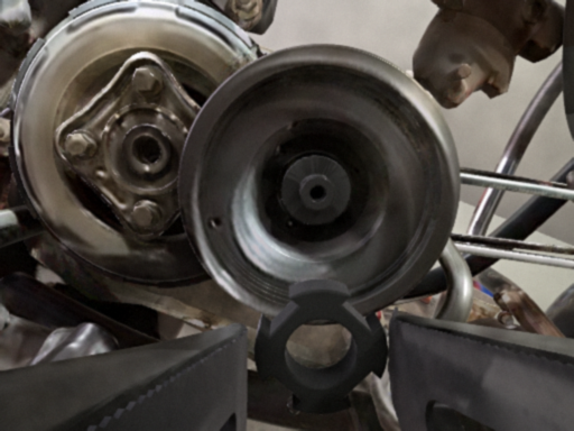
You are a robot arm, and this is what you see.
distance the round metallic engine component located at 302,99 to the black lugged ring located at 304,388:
100 mm.
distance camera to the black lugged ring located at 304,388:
66 mm.
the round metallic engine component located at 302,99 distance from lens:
130 mm.
